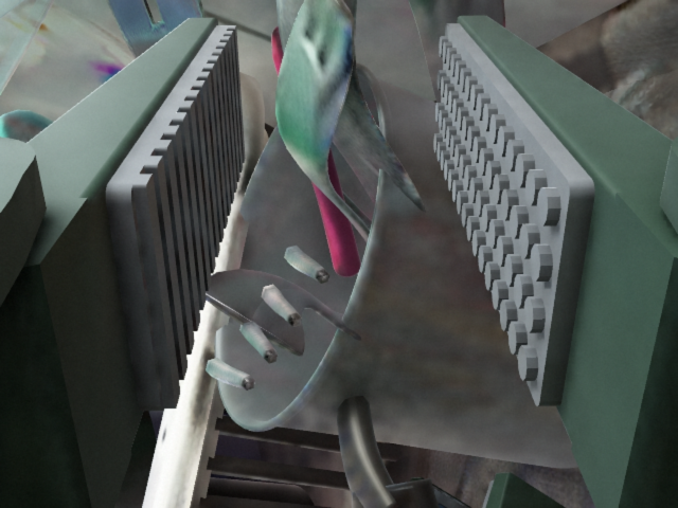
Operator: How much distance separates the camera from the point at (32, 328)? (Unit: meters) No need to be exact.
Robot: about 0.05 m
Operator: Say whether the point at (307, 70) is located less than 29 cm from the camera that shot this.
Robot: yes
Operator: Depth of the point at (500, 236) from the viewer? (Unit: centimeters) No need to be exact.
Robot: about 8 cm
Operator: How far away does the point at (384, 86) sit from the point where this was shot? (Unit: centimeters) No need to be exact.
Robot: about 19 cm
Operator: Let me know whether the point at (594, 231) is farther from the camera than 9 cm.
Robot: no
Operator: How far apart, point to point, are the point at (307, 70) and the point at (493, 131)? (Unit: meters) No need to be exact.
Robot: about 0.07 m
